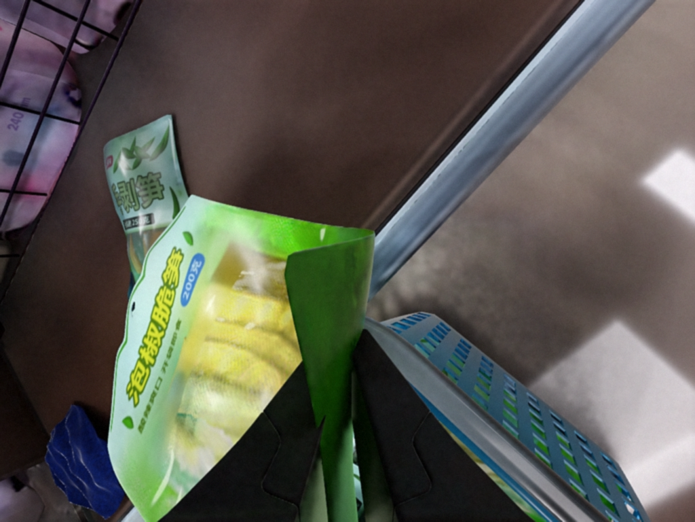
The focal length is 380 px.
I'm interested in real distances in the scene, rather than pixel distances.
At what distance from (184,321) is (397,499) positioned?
0.487ft

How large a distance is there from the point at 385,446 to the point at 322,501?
2.1cm

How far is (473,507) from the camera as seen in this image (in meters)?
0.05

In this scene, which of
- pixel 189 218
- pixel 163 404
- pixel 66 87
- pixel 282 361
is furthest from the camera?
pixel 66 87

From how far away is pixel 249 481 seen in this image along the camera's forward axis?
0.05 metres

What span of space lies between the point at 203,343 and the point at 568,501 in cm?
16.2

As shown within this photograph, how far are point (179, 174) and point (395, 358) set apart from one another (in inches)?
9.85

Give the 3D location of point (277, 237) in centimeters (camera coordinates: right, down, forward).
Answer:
(-2.9, -1.0, 15.9)

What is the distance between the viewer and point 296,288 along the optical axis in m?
0.06

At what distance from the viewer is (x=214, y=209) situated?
18.1 centimetres

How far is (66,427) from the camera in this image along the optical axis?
40.1cm

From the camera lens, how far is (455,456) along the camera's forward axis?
54mm

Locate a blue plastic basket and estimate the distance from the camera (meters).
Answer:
(503, 449), 0.161 meters

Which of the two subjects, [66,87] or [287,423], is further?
[66,87]

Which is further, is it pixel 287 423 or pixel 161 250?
pixel 161 250

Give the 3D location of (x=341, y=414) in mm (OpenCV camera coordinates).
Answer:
(-1, 30, 73)

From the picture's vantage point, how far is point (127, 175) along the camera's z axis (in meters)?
0.33

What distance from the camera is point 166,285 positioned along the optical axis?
0.19 metres
